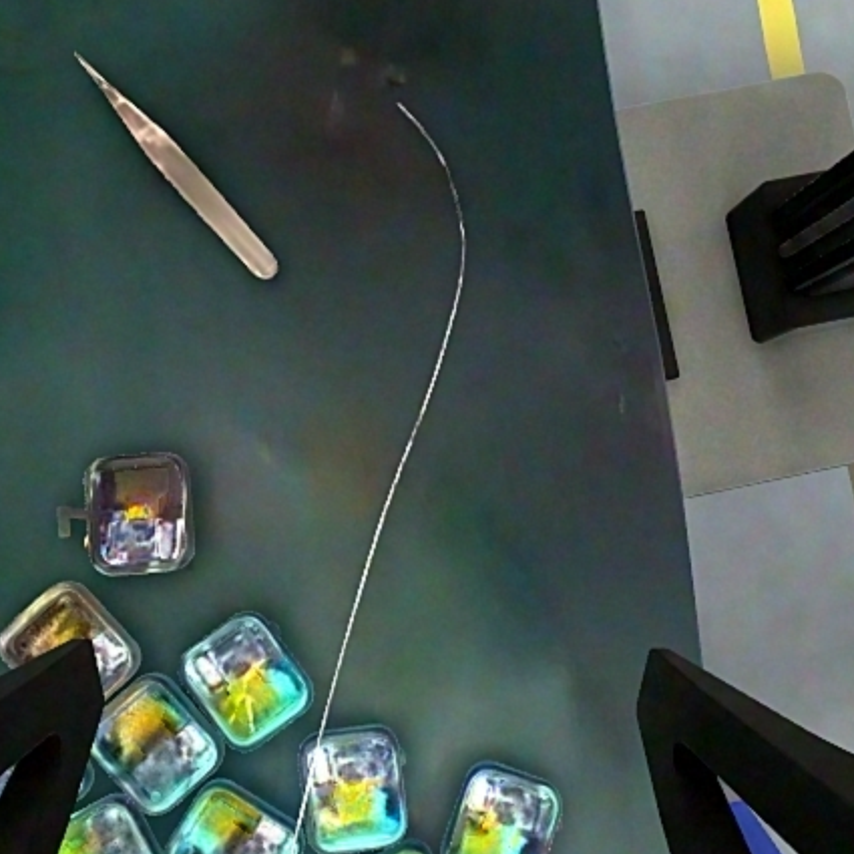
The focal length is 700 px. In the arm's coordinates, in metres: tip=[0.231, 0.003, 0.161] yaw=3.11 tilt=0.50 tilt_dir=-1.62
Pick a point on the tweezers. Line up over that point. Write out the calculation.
Tweezers: at (155, 139)
Going straight down, the gripper lands at: (377, 579)
Gap right in the picture ≈ -0.086 m
Gap up in the picture ≈ 0.163 m
Picture right, in the arm's axes = (cos(yaw), sin(yaw)) = (cos(3.11), sin(3.11)) = (-1.000, 0.032)
Picture up, in the arm's axes = (-sin(yaw), cos(yaw)) = (-0.032, -1.000)
Move = gap right × picture right + gap up × picture up = -0.086 × (-1.000, 0.032) + 0.163 × (-0.032, -1.000) = (0.081, -0.166) m
Target = tip + move = (0.231, 0.003) + (0.081, -0.166) = (0.312, -0.163) m
Distance to move = √(0.081² + (-0.166)²) = 0.185 m
Lined up before the move (within 0.02 m)? 0.185 ≥ 0.02, so no
